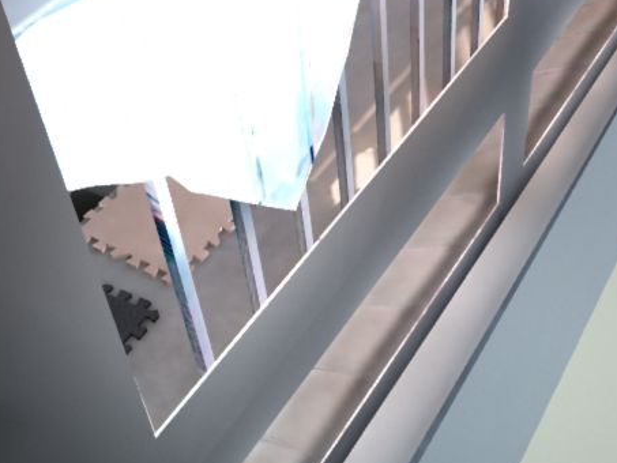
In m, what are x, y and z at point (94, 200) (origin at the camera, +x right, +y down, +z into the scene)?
(-0.520, -0.075, 2.269)

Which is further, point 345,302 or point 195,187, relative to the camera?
point 345,302

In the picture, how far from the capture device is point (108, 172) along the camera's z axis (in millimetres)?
848

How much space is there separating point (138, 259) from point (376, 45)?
0.748 m

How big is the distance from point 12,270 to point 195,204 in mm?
1391

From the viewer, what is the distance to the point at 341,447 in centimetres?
120.9

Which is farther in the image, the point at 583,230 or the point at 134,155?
the point at 583,230

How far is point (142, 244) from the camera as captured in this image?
189.5 cm

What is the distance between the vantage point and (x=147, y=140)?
887mm

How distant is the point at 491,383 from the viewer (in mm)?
1524

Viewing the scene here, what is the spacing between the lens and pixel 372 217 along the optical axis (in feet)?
3.440

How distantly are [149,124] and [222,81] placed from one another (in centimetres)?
13.1

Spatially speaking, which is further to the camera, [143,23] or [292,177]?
[292,177]

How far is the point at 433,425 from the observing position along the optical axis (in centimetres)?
130.7

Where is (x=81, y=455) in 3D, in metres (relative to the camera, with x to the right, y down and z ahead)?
(-0.172, 0.170, 0.709)

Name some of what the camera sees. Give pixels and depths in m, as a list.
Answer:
- white hanging cloth (196, 29): 0.913 m

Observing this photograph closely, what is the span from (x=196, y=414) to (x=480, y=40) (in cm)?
111.5

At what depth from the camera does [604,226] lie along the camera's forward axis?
6.822 feet
